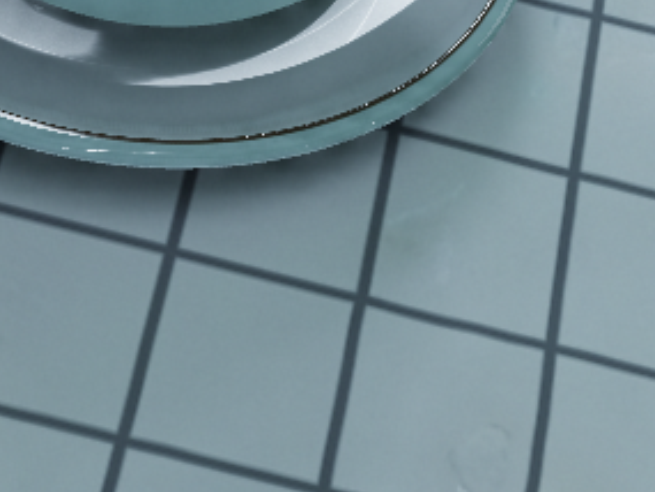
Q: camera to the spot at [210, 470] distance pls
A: Around 536 millimetres.
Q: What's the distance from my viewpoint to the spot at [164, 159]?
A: Around 554 millimetres.
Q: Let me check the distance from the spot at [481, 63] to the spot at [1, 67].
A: Around 108 millimetres.
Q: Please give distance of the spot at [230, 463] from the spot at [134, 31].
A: Around 104 millimetres.
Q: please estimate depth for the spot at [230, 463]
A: Around 538 millimetres.
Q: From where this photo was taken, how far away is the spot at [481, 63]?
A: Around 615 millimetres.
